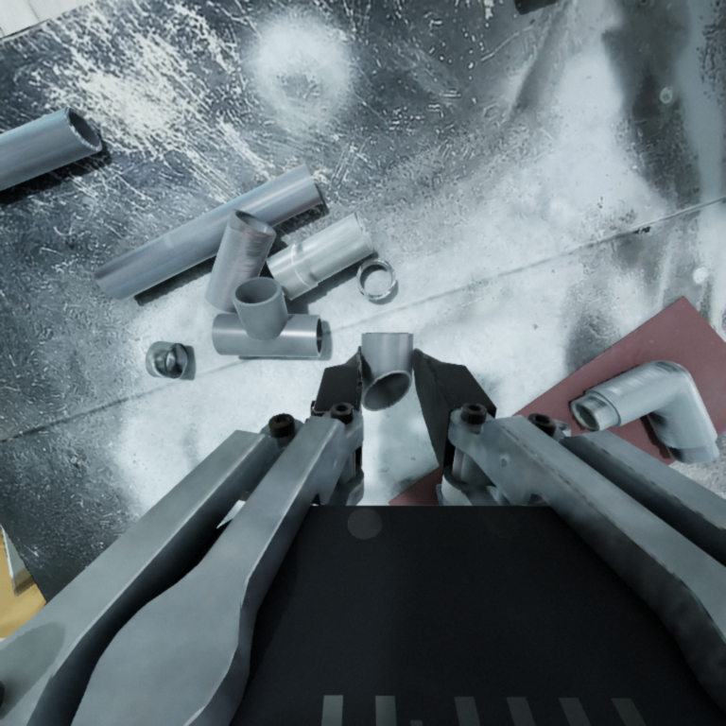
The grey pipe elbow fitting located at (684, 407) to the grey pipe coupler located at (329, 243), how far? I need it in centimetres. Number only.
Answer: 23.4
How far does the short grey straight pipe located at (250, 245) lie from the point of view of this shot? I need it in centimetres. Number only.
Answer: 15.5
How far into the scene is the grey pipe elbow fitting located at (684, 407), counting from the camera? I need it in centimetres. Number only.
Answer: 17.4
Distance between the long grey pipe located at (161, 259) and the grey pipe ring located at (176, 360) please
I need it in centimetres. Number only.
Answer: 6.7
Please tell me the depth of the long grey pipe located at (161, 259) as seen from the camera. I need it in centimetres. Number only.
Answer: 17.1
Determine whether the grey pipe ring located at (176, 360) or the grey pipe tee fitting located at (256, 310) is closer to the camera.
Answer: grey pipe tee fitting
camera to the grey pipe coupler located at (329, 243) distance pls
I need it in centimetres. Number only.
Answer: 16.5
